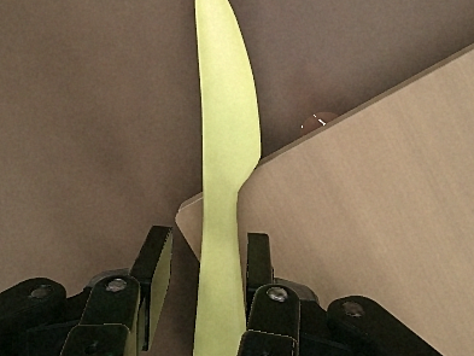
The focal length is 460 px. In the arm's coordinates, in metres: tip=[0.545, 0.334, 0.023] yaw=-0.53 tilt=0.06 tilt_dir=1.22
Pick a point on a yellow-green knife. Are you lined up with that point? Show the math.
Yellow-green knife: at (228, 139)
Going straight down, the gripper lands at: (216, 243)
Gap right in the picture: about 0.003 m
Gap up in the picture: about 0.041 m
Picture right, in the arm's axes = (cos(yaw), sin(yaw)) = (cos(-0.53), sin(-0.53)) = (0.863, -0.506)
Picture up, in the arm's axes = (-sin(yaw), cos(yaw)) = (0.506, 0.863)
Move = gap right * picture right + gap up * picture up = 0.003 * (0.863, -0.506) + 0.041 * (0.506, 0.863) = (0.023, 0.034) m
New position = tip + move = (0.545, 0.334) + (0.023, 0.034) = (0.568, 0.368) m
Distance to move = sqrt(0.023^2 + 0.034^2) = 0.041 m
Lined up (within 0.02 m)? 0.041 >= 0.02, so no
